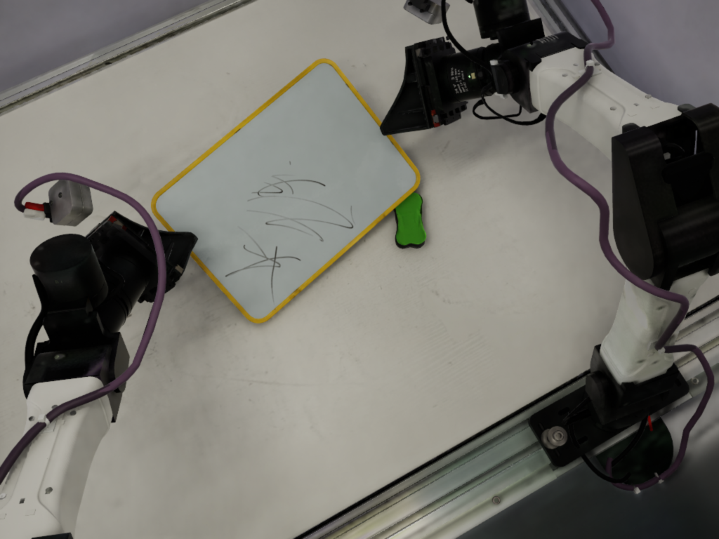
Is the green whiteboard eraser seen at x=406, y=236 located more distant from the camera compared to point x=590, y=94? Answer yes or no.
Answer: yes
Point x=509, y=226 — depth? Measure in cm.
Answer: 107.0 centimetres
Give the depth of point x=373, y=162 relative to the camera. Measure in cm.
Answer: 104.6 centimetres
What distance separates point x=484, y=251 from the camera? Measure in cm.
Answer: 105.9 centimetres
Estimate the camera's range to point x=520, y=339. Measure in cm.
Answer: 102.4 centimetres
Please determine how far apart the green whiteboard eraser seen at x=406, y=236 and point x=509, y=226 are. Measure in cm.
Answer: 14.3 centimetres
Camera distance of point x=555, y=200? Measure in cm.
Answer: 108.2 centimetres
